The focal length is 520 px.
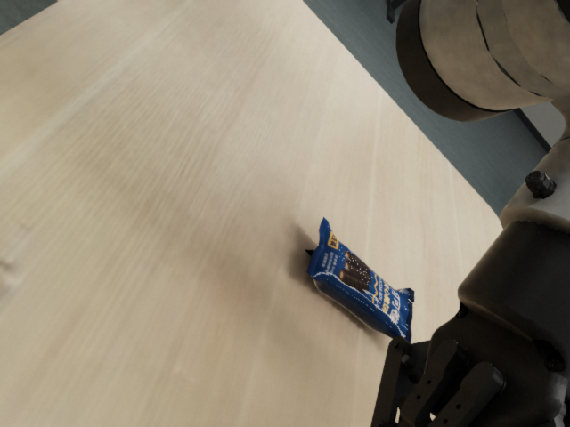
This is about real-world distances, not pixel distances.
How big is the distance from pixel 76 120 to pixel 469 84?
24.0 cm

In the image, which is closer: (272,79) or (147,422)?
(147,422)

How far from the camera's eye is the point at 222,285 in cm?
34.9

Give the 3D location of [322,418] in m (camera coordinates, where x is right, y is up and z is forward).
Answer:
(0.026, -0.141, 0.354)

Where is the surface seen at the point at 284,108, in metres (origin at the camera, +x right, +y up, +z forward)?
(0.000, 0.110, 0.542)

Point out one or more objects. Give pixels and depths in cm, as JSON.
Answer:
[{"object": "blue snack packet", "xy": [344, 269], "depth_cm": 41.9}]

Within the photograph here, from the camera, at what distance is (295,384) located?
1.153 feet

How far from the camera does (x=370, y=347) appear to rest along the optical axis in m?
0.436

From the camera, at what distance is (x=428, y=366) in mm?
262

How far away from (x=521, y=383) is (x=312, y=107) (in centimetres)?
42.3

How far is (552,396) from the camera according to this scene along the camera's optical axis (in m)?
0.212

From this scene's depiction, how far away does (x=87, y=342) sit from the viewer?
262 millimetres

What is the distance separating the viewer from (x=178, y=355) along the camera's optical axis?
0.297 m

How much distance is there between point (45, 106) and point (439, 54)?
0.779ft

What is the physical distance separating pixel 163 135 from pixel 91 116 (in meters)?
0.057

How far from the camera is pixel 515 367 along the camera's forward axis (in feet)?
0.762

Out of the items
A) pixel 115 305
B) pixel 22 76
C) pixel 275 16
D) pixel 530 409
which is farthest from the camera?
pixel 275 16

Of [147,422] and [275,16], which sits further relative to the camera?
[275,16]
